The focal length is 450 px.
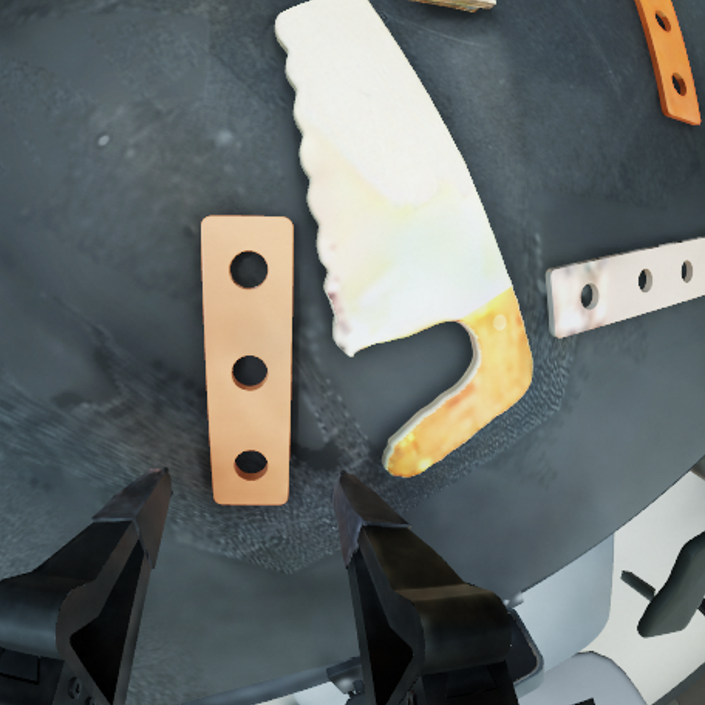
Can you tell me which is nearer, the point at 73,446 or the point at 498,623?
the point at 498,623

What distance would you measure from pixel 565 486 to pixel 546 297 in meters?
0.094

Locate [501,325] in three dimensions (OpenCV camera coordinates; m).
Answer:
(0.057, -0.011, 0.167)

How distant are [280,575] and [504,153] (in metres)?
0.200

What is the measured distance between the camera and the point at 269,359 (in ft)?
0.506

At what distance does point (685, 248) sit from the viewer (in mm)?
182

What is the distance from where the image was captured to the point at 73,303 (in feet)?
0.463

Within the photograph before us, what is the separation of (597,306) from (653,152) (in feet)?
0.284

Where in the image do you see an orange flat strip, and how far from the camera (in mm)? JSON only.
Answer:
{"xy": [687, 104], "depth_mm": 167}

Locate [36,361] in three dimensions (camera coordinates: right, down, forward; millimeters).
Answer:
(-119, 2, 142)

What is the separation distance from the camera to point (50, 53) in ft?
0.383

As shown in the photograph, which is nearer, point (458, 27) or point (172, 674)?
point (458, 27)

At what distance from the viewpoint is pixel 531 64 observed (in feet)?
0.506

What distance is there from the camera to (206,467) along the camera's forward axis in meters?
0.166

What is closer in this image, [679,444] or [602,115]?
[602,115]

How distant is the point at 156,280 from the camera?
0.146 metres

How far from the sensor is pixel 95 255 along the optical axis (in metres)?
0.139

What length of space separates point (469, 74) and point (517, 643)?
0.255 metres
